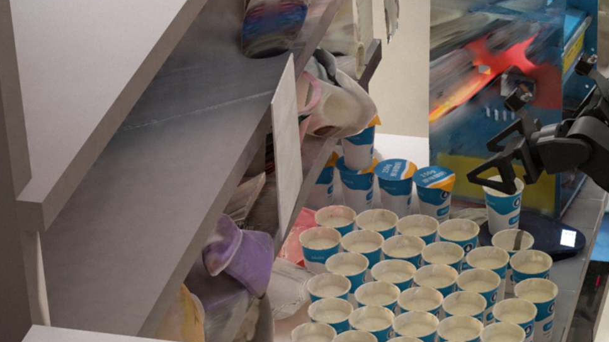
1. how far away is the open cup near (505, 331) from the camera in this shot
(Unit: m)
around 3.45 meters
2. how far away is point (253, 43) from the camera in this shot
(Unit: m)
around 3.50 meters
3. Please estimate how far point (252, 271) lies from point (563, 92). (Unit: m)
around 0.90 meters
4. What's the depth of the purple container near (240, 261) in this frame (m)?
around 3.29 meters
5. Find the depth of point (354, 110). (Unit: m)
around 3.72 meters
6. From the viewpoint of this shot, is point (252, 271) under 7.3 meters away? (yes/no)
yes
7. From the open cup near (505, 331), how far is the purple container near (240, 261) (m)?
around 0.46 meters
